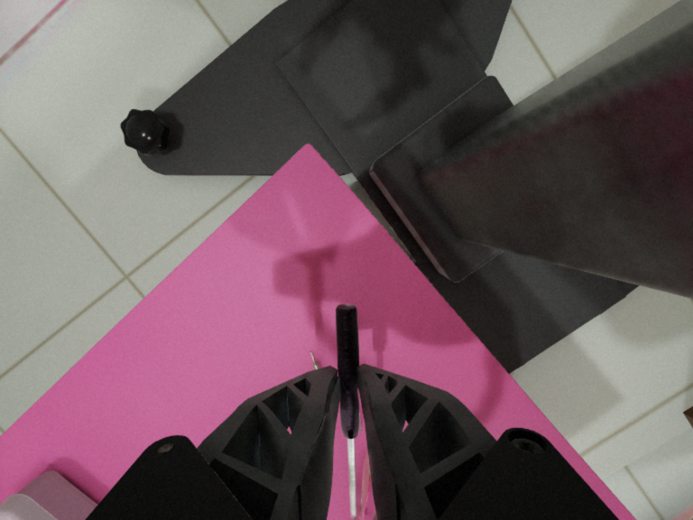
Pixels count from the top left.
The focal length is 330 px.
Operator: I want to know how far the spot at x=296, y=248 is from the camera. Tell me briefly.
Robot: Approximately 162mm.
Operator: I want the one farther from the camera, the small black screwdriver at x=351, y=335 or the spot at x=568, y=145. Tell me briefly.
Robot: It's the spot at x=568, y=145.
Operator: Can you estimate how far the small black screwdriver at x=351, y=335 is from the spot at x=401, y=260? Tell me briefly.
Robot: About 64mm apart.
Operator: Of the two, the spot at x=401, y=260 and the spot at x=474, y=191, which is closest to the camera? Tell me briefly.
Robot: The spot at x=401, y=260, it seems.
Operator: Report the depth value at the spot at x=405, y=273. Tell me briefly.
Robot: 164mm, roughly.
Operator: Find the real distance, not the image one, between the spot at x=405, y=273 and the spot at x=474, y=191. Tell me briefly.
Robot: Just about 182mm.
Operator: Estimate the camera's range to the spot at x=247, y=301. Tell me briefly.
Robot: The camera is 166mm from the spot at x=247, y=301.
